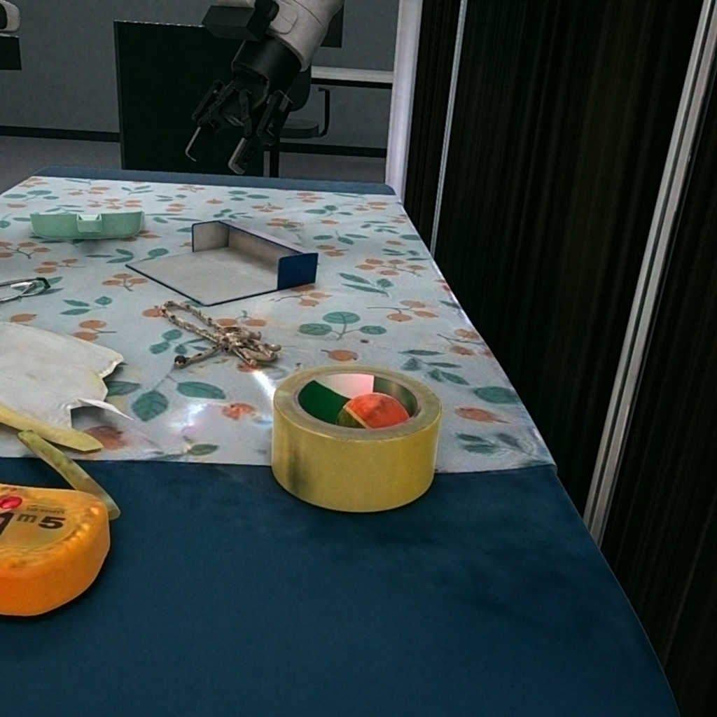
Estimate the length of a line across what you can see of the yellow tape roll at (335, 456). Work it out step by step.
Real size ≈ 9.8 cm
Edge pixels: (272, 433), (437, 443)
Apparent size = √((437 − 272)² + (443 − 433)²) = 165 px
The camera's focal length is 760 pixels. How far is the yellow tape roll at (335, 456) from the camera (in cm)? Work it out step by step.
Distance = focal length × real size ÷ apparent size = 760 × 9.8 ÷ 165 = 45.1 cm
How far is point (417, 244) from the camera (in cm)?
100.3
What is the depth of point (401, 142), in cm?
179.5
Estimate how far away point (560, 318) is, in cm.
107.1
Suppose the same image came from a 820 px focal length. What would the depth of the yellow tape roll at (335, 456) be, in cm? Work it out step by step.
Distance = focal length × real size ÷ apparent size = 820 × 9.8 ÷ 165 = 48.7 cm
